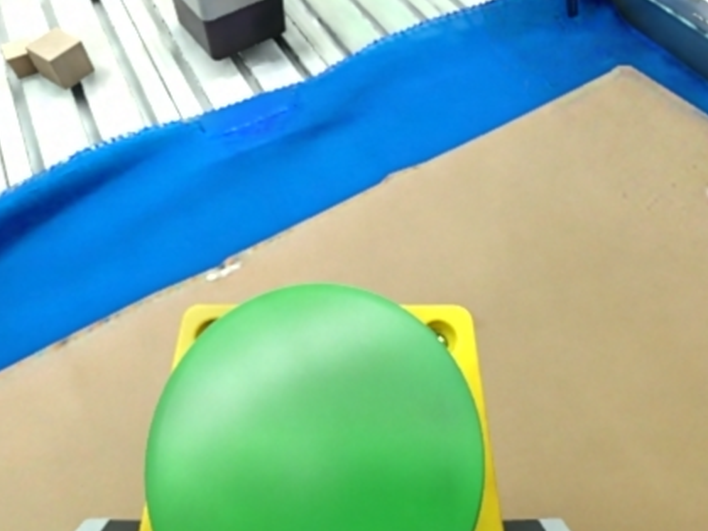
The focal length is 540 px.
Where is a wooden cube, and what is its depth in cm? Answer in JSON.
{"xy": [68, 58], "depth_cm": 39.3}
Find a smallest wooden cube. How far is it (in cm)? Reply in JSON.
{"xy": [26, 65], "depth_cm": 40.6}
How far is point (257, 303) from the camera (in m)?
0.108
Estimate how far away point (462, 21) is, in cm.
43.6
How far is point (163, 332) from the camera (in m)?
0.281
